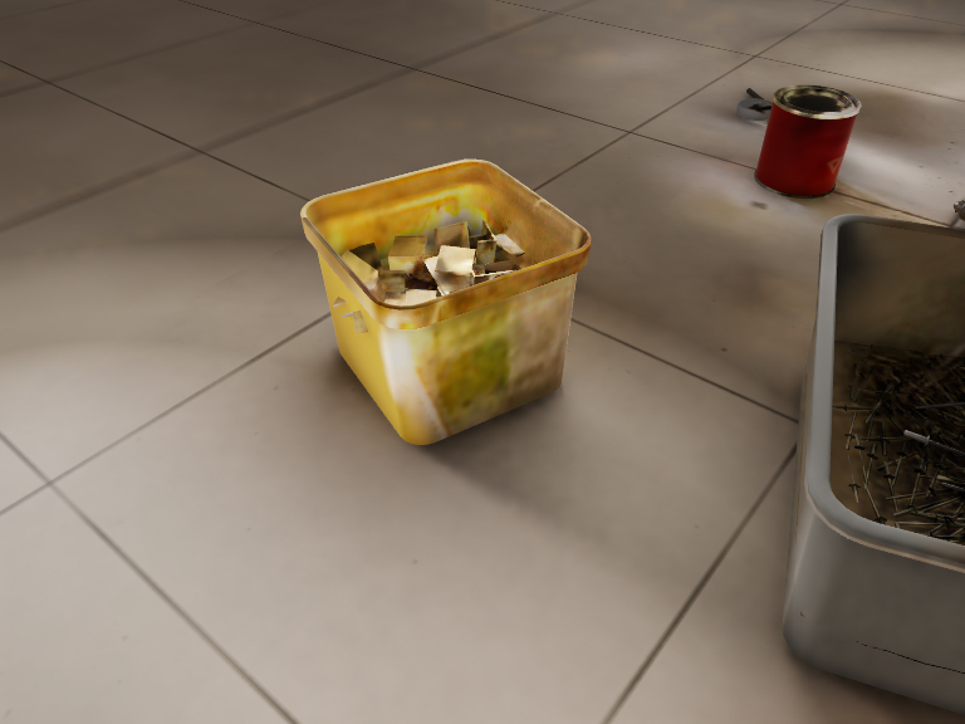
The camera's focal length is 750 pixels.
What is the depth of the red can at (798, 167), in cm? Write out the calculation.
Real size ≈ 6.9 cm
Edge pixels: (791, 197), (812, 118)
Size in pixels = √((812 − 791)² + (197 − 118)²) = 82 px
Depth = focal length × real size / size in pixels = 750 × 6.9 / 82 = 63.1 cm
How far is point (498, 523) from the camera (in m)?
0.387
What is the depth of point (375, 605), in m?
0.351
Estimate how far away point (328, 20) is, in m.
1.070
